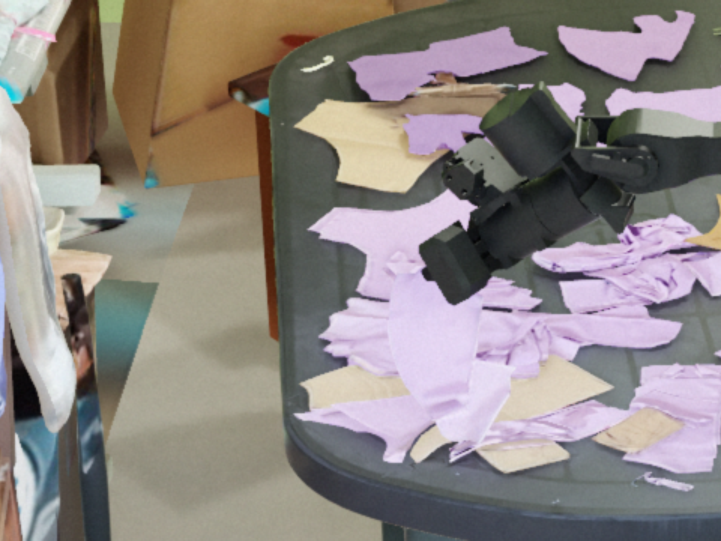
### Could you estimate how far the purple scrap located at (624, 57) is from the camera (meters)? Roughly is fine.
About 4.0 m.

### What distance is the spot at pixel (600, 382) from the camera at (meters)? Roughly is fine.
About 3.2 m.

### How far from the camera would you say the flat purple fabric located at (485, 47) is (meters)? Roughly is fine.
About 4.0 m.

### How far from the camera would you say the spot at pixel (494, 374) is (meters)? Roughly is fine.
About 3.0 m.

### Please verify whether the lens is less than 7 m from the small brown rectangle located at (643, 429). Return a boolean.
True

